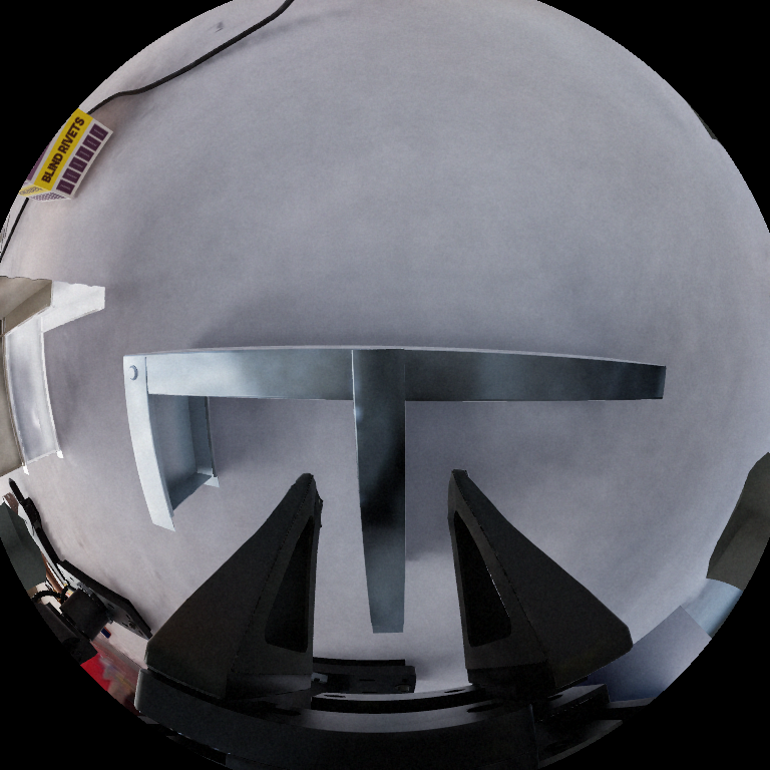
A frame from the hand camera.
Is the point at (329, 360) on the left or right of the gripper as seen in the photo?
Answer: left
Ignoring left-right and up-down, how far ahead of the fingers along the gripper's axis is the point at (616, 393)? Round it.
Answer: ~1 centimetre
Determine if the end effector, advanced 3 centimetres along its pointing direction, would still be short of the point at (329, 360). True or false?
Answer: false
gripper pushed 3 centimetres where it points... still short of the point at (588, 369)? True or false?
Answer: false
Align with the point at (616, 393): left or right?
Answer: right
